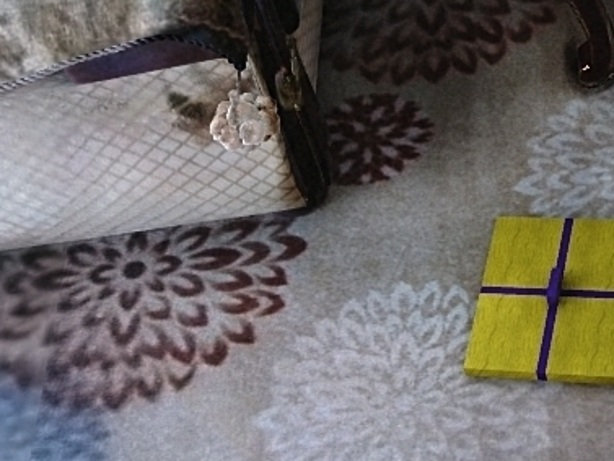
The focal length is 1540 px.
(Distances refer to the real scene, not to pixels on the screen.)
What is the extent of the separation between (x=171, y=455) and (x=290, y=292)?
0.341 m

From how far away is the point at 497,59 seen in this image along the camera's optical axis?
9.053 ft

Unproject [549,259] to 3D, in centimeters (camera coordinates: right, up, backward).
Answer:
(38.0, -4.6, -240.8)

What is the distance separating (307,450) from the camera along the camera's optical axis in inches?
91.23

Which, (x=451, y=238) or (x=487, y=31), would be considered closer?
(x=451, y=238)

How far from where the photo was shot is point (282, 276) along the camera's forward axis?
2.556 m

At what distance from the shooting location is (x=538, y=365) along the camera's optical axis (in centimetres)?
228.4

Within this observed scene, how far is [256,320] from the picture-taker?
8.231 ft

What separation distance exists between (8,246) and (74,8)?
2.266 ft

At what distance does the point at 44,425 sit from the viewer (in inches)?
97.58

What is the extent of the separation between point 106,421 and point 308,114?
590 mm

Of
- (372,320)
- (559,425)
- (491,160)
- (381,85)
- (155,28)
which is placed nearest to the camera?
(155,28)

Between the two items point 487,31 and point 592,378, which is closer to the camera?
point 592,378

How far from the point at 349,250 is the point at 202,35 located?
1.911ft

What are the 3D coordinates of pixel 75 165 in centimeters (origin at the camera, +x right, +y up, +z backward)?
(-37.7, 10.6, -250.7)

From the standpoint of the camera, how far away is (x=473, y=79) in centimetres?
274.3

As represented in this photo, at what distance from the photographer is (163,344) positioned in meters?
2.526
